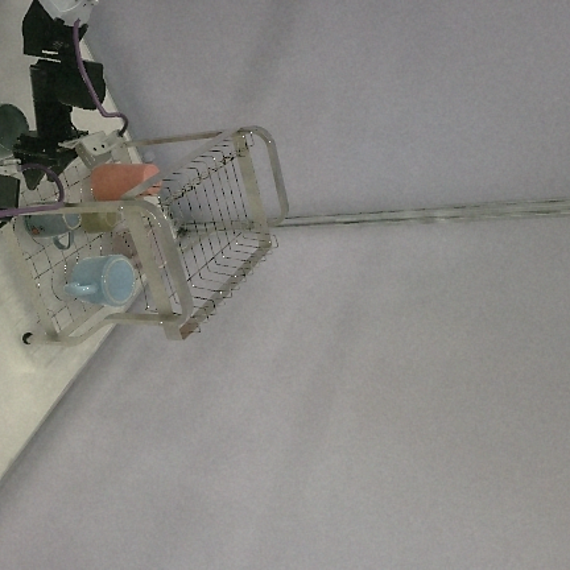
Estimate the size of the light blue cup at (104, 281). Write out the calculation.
True size ≈ 12.6 cm
Edges: (71, 281), (135, 281)
Apparent size = 135 − 71 = 64 px
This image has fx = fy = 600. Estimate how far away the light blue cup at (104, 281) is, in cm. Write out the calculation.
Depth = focal length × true size ÷ apparent size = 600 × 12.6 ÷ 64 = 118.1 cm
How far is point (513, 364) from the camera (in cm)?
94.2
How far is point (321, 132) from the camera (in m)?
1.289
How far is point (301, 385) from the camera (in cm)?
106.6
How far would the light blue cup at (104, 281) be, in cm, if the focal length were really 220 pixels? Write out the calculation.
Depth = focal length × true size ÷ apparent size = 220 × 12.6 ÷ 64 = 43.3 cm
